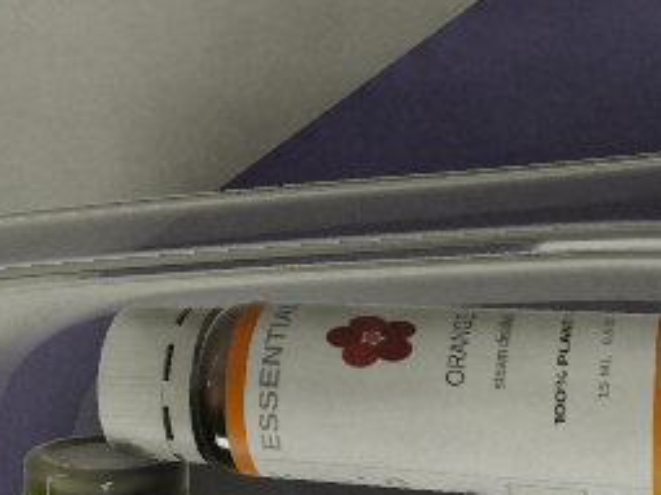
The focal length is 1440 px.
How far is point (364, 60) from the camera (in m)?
0.202
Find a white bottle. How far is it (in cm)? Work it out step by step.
Pixel: (589, 423)
Edge pixels: (451, 492), (458, 308)
Apparent span = √((458 - 451)² + (492 - 308)²) = 184 px
Physical span ≈ 2.3 cm
Distance from the camera = focal length × physical span / apparent span = 1440 × 2.3 / 184 = 18.0 cm
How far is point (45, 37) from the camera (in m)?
0.219
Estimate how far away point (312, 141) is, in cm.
20.4
